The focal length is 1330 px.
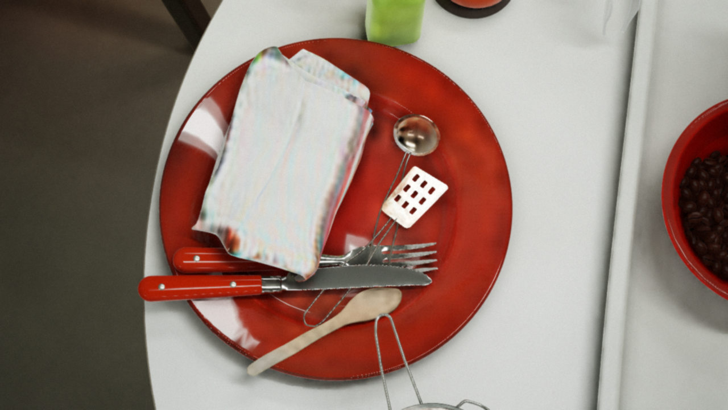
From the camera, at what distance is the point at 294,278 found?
0.96 m

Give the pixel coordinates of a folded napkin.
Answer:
(269, 138)

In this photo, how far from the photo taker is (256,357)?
3.082 feet

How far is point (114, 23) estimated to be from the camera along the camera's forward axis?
71.36 inches

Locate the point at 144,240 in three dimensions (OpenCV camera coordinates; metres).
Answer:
(-0.287, 0.046, 1.736)

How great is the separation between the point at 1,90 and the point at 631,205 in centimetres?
106.9

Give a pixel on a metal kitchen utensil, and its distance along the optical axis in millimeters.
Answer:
(393, 324), 897 millimeters

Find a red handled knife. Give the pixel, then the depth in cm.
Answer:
(340,273), 96.4 cm

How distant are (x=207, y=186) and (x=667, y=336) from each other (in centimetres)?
35.5

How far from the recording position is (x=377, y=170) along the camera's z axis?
999mm

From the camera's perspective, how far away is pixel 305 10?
3.395 feet

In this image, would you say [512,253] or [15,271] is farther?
[15,271]

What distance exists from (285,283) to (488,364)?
0.16m

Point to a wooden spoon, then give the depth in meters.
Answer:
(389, 299), 0.971 meters

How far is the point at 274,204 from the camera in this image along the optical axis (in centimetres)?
95.3

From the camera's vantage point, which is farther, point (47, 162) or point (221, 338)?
point (47, 162)

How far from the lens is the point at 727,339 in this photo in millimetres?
973

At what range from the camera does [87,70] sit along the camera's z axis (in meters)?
1.79

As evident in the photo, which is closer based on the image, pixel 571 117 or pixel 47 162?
pixel 571 117

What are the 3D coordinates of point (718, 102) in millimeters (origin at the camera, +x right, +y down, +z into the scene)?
(272, -79, 1023)

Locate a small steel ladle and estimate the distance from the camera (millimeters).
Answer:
(411, 135), 1003 millimeters

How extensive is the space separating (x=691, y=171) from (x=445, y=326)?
21.5 centimetres
